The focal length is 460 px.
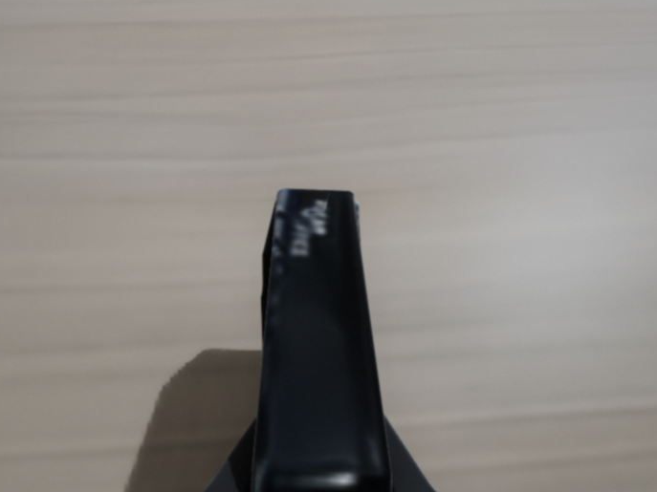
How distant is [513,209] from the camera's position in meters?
0.242

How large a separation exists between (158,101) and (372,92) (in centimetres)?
13.0

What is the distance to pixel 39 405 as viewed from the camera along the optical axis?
0.615ft

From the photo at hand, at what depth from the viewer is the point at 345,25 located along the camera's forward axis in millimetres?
319

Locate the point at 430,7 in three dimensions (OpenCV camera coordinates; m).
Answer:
(0.073, -0.171, 0.331)

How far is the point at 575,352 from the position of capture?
203 mm

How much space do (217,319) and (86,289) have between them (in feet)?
0.211

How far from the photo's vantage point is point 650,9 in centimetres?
33.4

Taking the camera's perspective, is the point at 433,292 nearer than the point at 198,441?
No

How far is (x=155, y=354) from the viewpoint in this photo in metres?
0.199

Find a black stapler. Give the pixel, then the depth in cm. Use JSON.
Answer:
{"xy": [317, 243], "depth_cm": 12.9}

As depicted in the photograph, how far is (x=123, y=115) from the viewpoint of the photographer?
10.69 inches

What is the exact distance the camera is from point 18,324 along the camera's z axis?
0.205 meters

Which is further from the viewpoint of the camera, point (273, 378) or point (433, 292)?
point (433, 292)

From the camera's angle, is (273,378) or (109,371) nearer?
(273,378)

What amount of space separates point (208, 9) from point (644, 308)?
32.2 cm

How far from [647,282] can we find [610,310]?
2.7 centimetres

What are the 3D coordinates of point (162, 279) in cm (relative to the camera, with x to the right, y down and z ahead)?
(-7.9, 1.6, 21.8)
